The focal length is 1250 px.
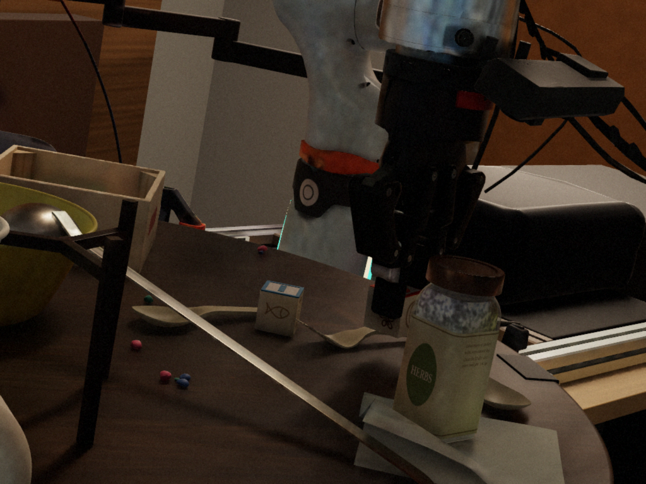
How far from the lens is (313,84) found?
1.43 m

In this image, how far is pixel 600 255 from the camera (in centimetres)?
168.1

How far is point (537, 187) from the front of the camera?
1737mm

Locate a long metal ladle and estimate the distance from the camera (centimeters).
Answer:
(190,317), 74.0 centimeters

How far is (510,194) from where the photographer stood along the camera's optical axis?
1644mm

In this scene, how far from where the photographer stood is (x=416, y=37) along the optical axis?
0.78m

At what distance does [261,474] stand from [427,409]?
0.407ft

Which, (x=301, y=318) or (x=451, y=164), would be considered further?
(x=301, y=318)

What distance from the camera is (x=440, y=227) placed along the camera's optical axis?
853mm

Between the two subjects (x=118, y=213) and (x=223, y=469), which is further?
(x=118, y=213)

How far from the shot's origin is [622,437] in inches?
86.89

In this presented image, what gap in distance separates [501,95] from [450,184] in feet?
0.38

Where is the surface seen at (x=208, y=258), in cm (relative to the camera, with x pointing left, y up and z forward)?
(9.7, -1.4, 106.6)

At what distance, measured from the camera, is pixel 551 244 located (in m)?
1.58

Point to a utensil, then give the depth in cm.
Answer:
(502, 401), 83.2 cm

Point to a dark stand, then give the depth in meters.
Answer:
(117, 259), 0.621 meters

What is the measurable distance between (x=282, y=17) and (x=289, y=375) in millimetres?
725

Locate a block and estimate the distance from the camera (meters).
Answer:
(272, 306), 0.886 meters

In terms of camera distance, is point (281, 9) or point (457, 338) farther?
point (281, 9)

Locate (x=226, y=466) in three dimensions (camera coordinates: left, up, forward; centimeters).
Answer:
(5.0, -11.7, 65.2)

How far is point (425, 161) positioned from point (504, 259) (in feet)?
2.39
